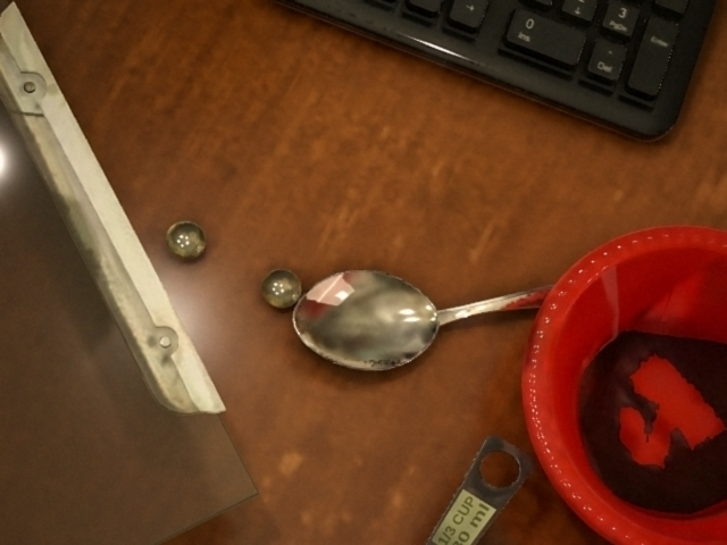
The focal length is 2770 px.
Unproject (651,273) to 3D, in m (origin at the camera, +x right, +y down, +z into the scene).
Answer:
(0.121, 0.000, 1.166)

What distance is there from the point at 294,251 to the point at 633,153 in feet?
0.525

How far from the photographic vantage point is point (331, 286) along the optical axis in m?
1.167

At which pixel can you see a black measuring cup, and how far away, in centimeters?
(466, 511), 112.3 centimeters

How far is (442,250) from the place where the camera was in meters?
1.193

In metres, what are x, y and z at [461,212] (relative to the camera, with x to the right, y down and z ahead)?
(0.043, -0.026, 1.200)

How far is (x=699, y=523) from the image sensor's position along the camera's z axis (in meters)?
1.151

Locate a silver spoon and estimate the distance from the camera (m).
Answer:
(353, 335), 1.170 m

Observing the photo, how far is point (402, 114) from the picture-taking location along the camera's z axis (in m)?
1.210

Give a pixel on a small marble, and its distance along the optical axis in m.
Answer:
(186, 239), 1.166 m

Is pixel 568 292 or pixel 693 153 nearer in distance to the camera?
pixel 568 292

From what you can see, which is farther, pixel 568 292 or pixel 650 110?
pixel 650 110

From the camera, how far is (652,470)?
3.854 ft

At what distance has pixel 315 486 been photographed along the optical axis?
115.2cm

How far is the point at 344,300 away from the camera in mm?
1172

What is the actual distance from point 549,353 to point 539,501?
71mm

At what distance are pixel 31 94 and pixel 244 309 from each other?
0.418 ft

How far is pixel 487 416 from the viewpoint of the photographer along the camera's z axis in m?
1.174

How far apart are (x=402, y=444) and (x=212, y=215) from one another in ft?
0.417
